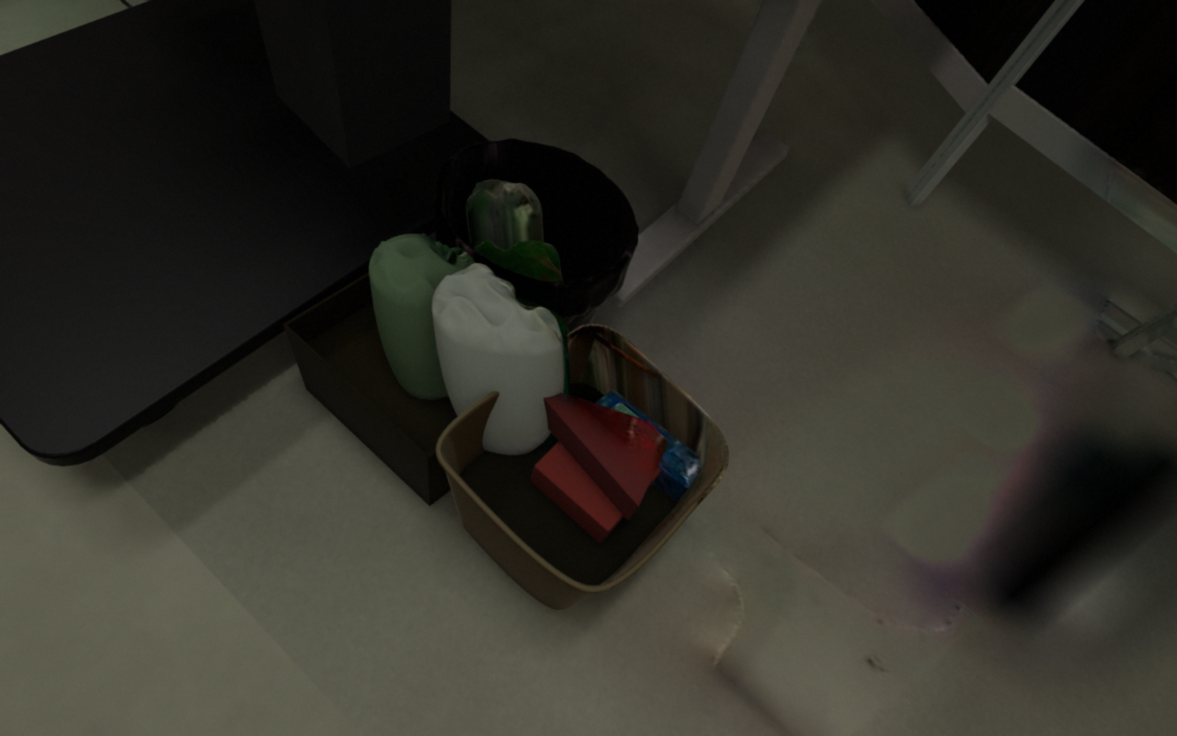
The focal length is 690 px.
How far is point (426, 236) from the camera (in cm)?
81.0
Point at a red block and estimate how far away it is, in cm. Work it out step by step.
Position in the image: (619, 465)
Opposite edges: (579, 465), (635, 416)
Span in the image = sqrt((635 - 579)^2 + (465 - 416)^2) = 74 px
Real span ≈ 8.7 cm
Distance from the camera = focal length * real span / span in the image = 690 * 8.7 / 74 = 81.1 cm
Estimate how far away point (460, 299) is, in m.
0.74
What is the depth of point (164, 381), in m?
0.81
